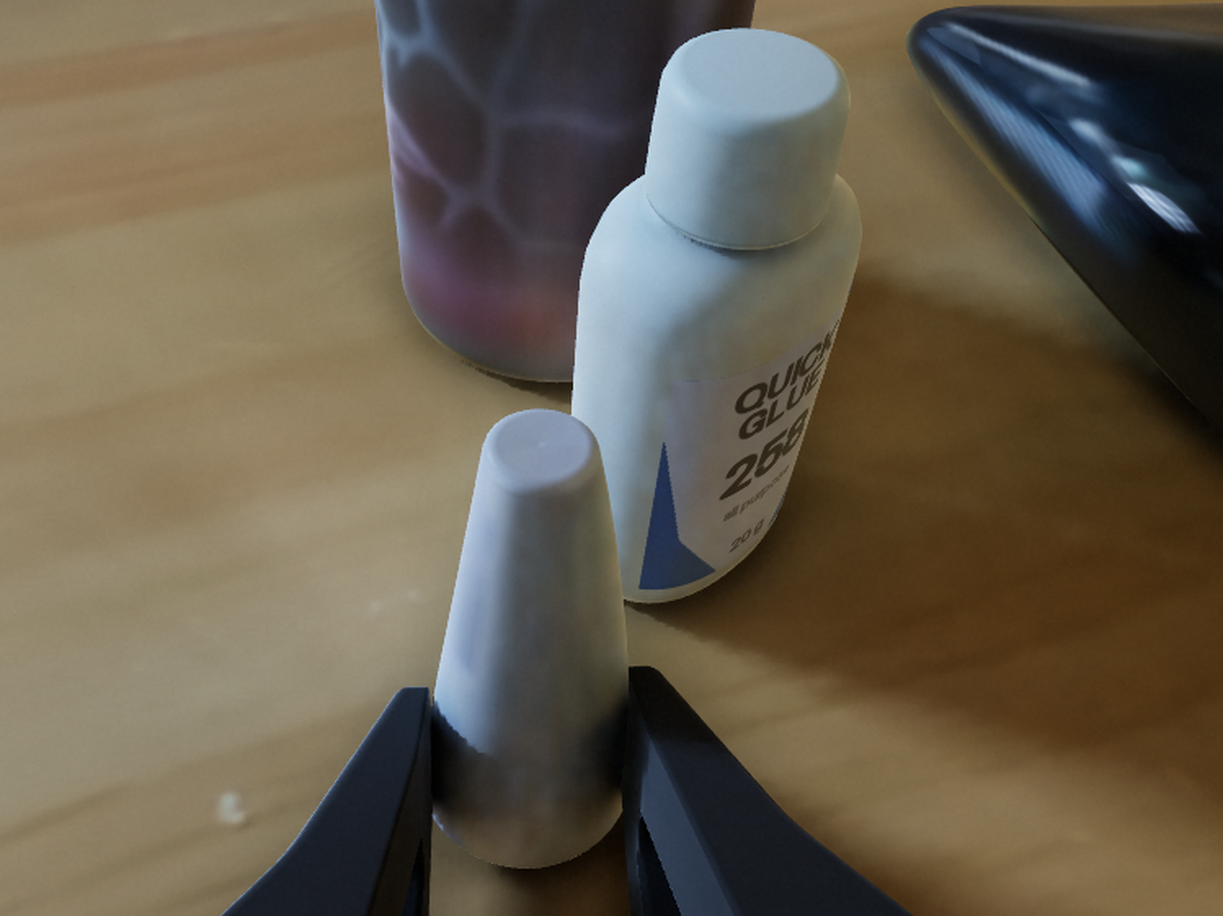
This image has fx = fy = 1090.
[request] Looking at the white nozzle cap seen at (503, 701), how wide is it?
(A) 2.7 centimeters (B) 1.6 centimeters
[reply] B
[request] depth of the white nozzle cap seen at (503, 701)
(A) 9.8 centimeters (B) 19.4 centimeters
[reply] A
